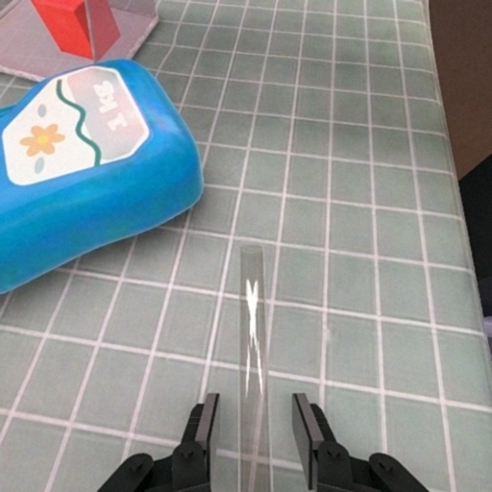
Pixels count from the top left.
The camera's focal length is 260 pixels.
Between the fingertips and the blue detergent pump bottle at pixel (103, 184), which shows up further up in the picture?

the blue detergent pump bottle at pixel (103, 184)

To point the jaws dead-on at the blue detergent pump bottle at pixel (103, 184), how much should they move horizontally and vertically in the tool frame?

left 8.7 centimeters / up 12.8 centimeters

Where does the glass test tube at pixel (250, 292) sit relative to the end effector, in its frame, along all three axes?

left 0.3 centimeters / up 6.0 centimeters / forward 3.5 centimeters

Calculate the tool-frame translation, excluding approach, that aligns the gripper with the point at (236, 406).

left 1.2 centimeters / down 1.1 centimeters

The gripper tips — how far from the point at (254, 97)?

roughly 28.2 centimeters

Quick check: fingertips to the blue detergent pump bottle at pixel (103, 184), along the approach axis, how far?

roughly 1.1 centimeters

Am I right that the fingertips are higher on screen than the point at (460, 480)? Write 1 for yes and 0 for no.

1

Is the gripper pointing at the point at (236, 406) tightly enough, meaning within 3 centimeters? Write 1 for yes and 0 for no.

1

